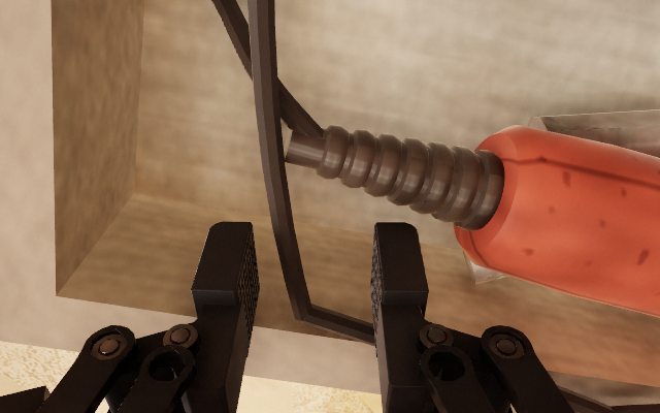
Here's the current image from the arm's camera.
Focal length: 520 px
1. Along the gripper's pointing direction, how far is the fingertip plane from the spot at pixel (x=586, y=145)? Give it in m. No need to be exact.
0.01 meters
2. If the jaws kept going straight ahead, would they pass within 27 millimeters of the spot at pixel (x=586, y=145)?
no
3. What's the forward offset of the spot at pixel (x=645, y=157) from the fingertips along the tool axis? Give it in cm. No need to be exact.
1 centimeter
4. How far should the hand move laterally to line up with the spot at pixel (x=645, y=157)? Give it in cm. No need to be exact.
6 centimeters right
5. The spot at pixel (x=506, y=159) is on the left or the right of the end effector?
right
